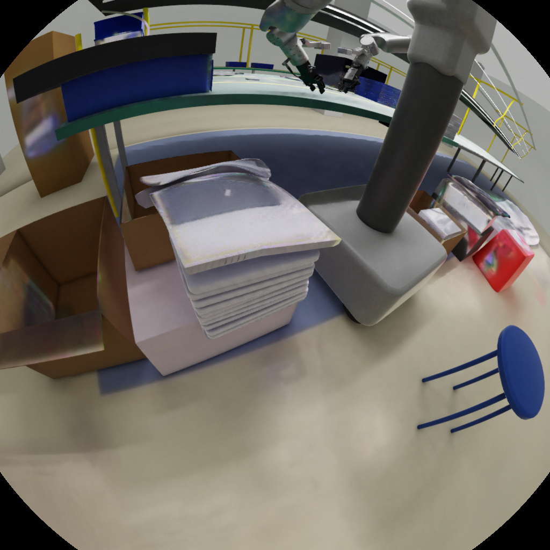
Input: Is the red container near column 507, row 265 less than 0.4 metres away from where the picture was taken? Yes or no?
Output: No.
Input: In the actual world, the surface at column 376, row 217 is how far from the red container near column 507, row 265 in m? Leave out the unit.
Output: 1.215
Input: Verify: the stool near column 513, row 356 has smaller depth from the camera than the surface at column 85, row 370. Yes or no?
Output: Yes.
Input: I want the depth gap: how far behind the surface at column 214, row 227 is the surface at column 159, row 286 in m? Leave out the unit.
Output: 0.189
